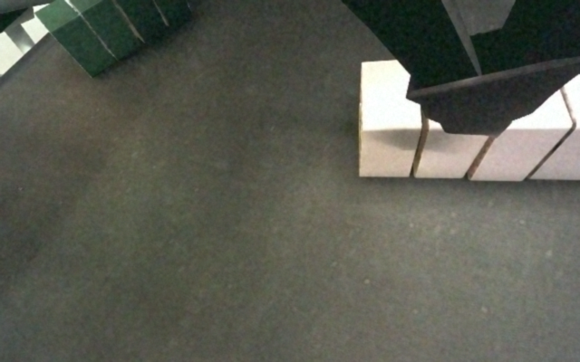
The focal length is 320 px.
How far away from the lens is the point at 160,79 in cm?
21.0

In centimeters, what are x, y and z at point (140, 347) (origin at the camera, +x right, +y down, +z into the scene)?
(-6.0, 6.7, 12.7)

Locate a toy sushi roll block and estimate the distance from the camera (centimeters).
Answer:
(381, 131), 11.6 centimeters

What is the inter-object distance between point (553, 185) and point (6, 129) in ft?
1.018

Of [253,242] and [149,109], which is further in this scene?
[149,109]

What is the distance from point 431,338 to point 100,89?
0.239m

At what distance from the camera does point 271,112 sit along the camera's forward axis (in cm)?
17.8

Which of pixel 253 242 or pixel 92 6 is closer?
pixel 253 242

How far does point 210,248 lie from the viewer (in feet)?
0.470

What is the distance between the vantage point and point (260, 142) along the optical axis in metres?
0.169

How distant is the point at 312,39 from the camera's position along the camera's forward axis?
203 millimetres

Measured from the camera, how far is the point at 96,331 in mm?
134

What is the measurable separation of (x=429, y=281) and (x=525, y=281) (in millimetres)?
33

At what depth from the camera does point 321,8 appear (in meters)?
0.218

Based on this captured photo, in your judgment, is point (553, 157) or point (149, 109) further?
point (149, 109)

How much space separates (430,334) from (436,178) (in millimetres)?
64

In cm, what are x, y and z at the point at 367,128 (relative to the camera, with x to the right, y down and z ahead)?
(2.8, -1.9, 11.6)

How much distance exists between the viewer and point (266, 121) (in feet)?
0.575
